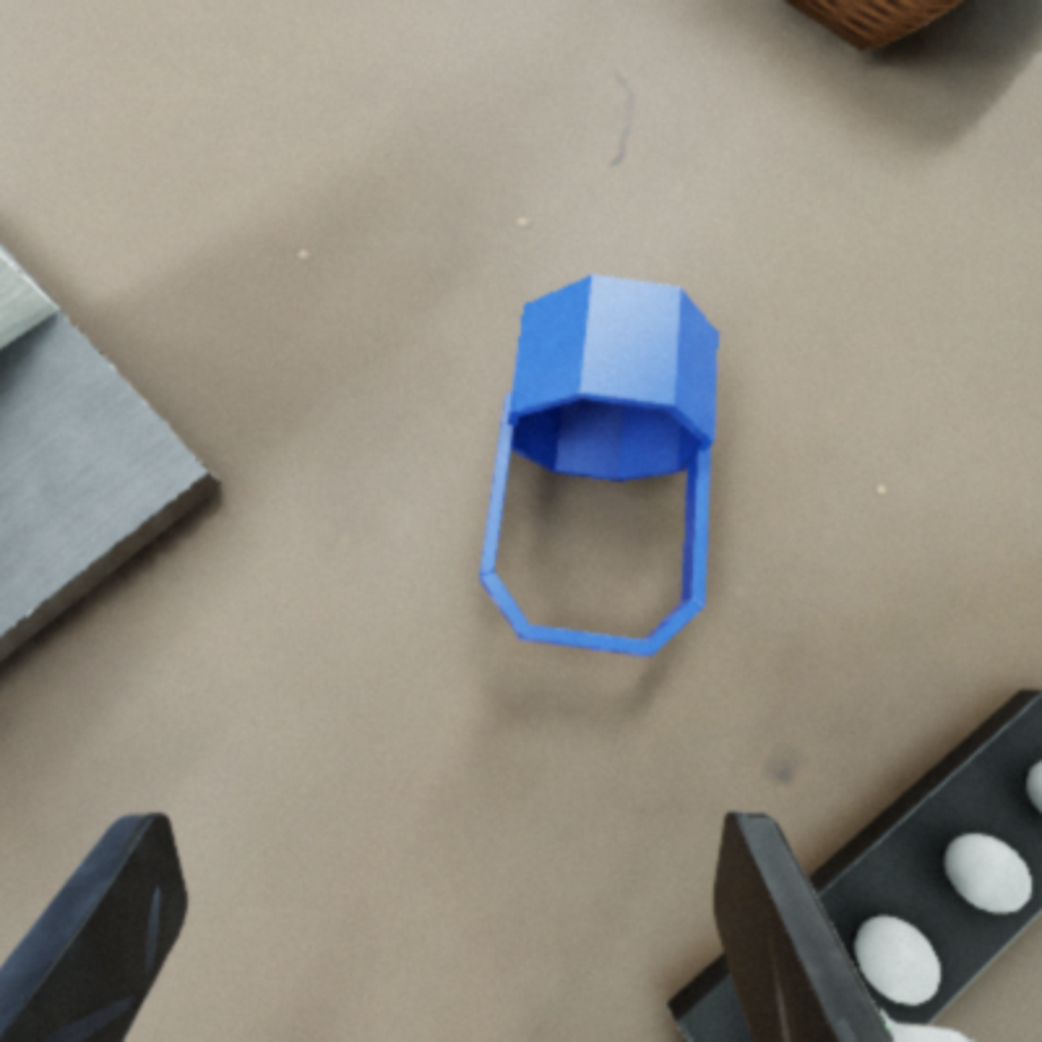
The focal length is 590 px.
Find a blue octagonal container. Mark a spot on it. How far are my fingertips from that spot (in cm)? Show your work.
Where the fingertips would meet: pixel (453, 802), depth ≈ 10.2 cm
Blue octagonal container: pixel (631, 368), depth ≈ 16.1 cm
Ahead = object depth − fingertip depth = 16.1 − 10.2 = 5.9 cm
Right of the fingertips ≈ 4.3 cm
Down from the fingertips ≈ -9.0 cm
Distance = √(ahead² + right² + down²) = √(5.9² + 4.3² + (-9.0)²) = 11.6 cm
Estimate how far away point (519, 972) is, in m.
0.176
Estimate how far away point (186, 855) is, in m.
0.180
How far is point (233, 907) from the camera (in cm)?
17.7
